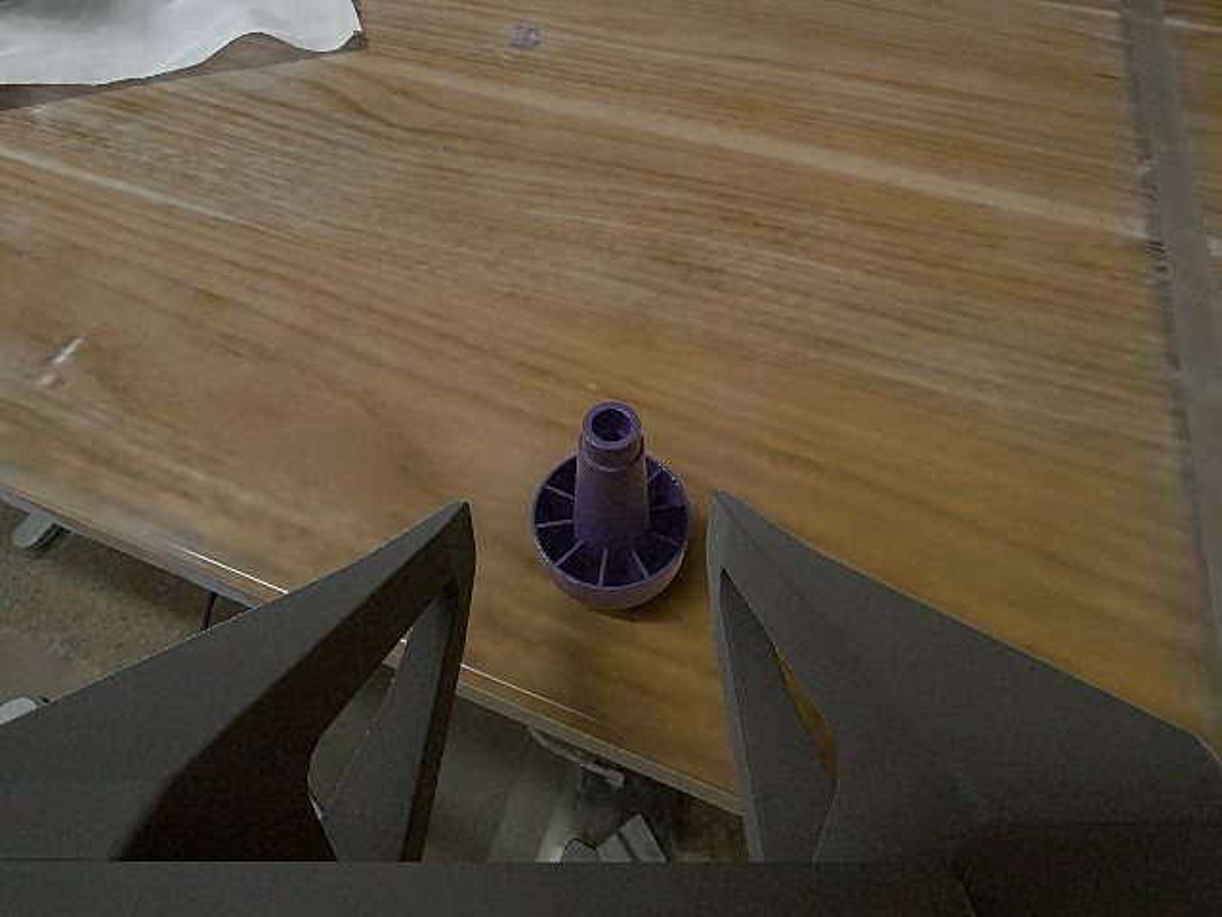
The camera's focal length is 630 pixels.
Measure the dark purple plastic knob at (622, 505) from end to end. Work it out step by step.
Physical size ≈ 3.8 cm
Edges: (566, 593), (653, 458)
Size in the image = √((653 − 566)² + (593 − 458)²) = 161 px
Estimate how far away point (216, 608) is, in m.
1.040
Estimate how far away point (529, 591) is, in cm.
14.8
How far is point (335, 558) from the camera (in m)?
0.152
